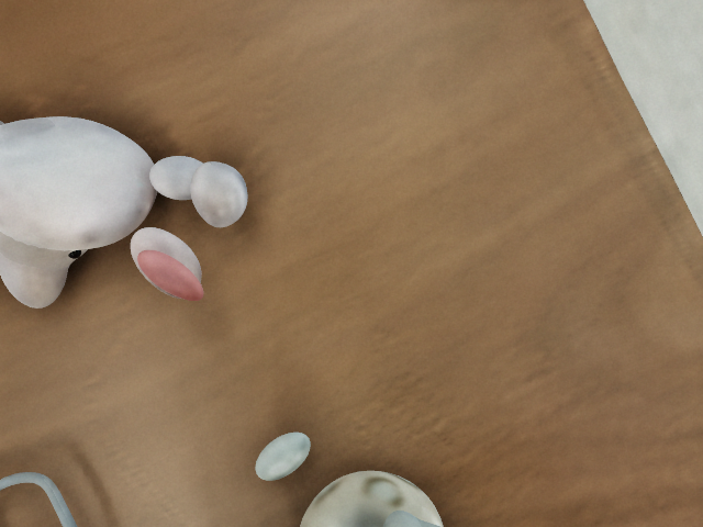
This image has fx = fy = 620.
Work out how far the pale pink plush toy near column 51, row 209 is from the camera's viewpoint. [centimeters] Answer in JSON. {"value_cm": 12.5}
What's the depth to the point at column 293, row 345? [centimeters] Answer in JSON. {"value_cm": 15.3}
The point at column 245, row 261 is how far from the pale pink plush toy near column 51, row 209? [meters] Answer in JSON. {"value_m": 0.046}
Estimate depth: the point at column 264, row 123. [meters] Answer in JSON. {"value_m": 0.152}
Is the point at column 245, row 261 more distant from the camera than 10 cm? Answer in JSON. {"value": true}
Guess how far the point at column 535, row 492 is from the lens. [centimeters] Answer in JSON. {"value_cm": 15.2}
